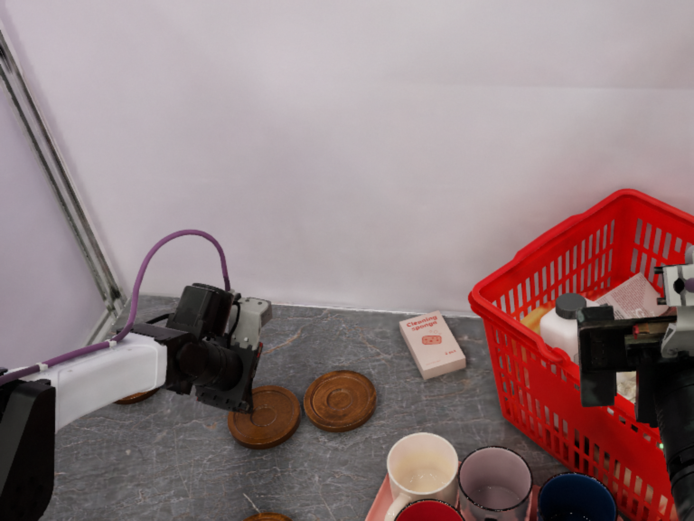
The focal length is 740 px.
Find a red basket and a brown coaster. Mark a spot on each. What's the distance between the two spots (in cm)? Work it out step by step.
Red basket: pixel (529, 262), depth ≈ 95.5 cm
Brown coaster: pixel (346, 402), depth ≈ 110.7 cm
Difference across the image ≈ 31.6 cm
Depth difference = 110.7 - 95.5 = 15.2 cm
Straight-line distance = sqrt(difference across the image^2 + depth difference^2) = sqrt(31.6^2 + 15.2^2) = 35.1 cm
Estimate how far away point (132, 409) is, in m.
1.157
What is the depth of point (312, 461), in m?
1.041
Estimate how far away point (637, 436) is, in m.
0.794
